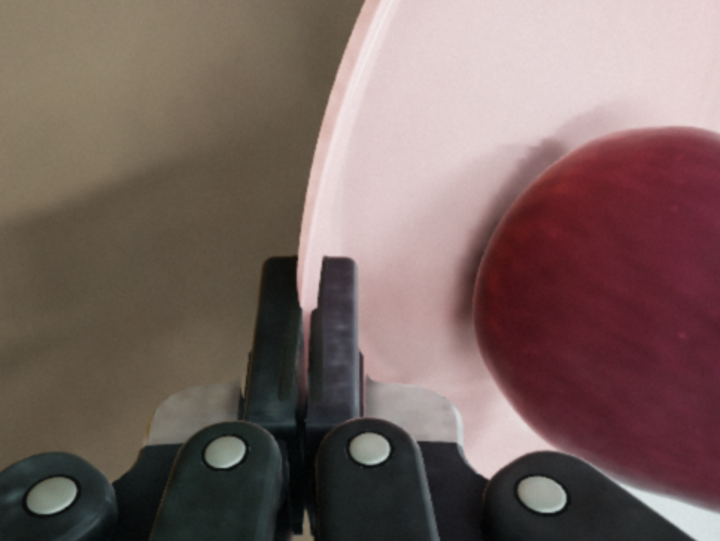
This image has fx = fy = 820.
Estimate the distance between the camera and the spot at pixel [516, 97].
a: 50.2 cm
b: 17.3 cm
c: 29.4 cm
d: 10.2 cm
b

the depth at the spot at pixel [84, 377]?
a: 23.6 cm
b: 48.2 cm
a

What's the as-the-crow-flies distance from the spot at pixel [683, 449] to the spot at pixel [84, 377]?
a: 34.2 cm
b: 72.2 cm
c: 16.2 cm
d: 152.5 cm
c

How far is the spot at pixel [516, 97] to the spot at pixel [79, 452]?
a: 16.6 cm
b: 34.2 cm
a

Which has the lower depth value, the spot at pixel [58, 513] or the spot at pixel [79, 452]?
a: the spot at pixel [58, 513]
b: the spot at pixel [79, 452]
a

